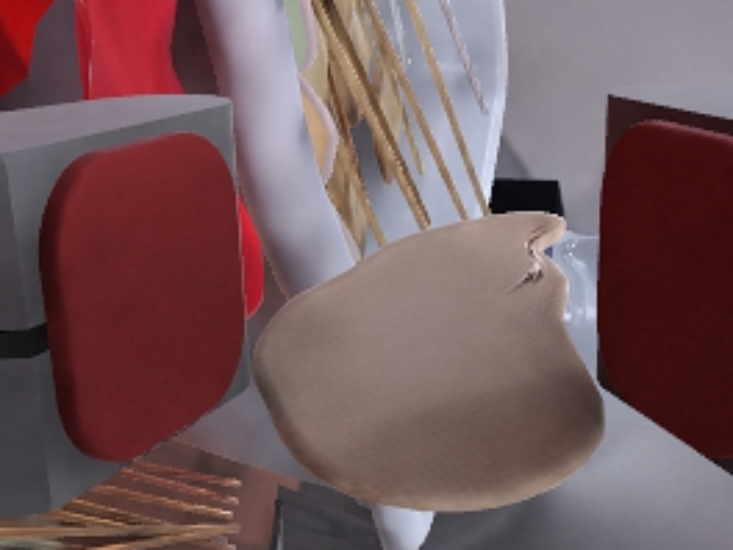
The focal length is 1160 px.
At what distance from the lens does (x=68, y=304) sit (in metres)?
0.105

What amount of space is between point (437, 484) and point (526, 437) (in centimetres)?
1.4

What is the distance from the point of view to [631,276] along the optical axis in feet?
0.403

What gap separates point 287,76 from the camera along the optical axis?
0.717ft

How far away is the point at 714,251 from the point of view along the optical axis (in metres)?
0.108

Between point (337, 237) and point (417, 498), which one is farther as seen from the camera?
point (337, 237)

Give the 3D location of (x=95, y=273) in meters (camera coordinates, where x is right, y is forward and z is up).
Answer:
(-0.025, 0.108, 0.000)

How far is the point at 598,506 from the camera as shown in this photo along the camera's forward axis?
2.866ft

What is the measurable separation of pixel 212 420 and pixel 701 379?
0.882 ft

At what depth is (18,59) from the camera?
0.675 ft

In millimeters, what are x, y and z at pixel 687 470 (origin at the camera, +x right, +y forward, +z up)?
(244, 867, -149)

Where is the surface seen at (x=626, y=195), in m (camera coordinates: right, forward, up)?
(0.027, 0.123, 0.008)

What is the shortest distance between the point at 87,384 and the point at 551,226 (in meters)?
0.092

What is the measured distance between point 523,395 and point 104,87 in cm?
8.0

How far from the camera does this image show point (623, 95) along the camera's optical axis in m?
0.128

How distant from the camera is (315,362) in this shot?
0.145 meters

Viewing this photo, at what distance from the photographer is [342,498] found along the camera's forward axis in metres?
0.639
